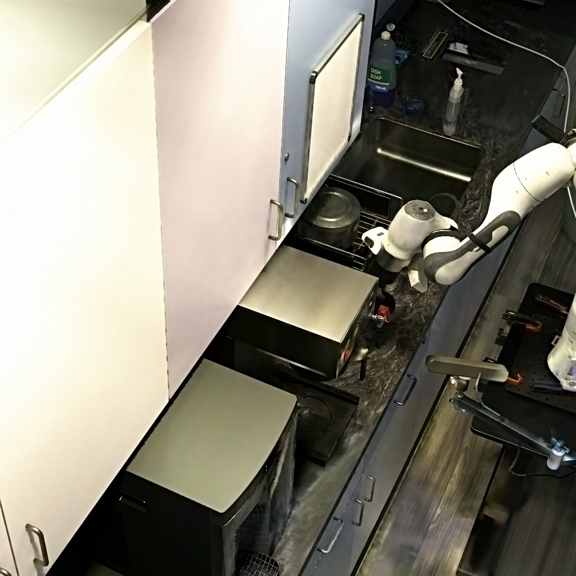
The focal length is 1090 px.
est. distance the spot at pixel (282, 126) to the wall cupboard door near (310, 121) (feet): 0.5
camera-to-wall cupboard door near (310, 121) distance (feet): 7.6
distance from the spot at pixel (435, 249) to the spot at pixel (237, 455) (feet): 2.5
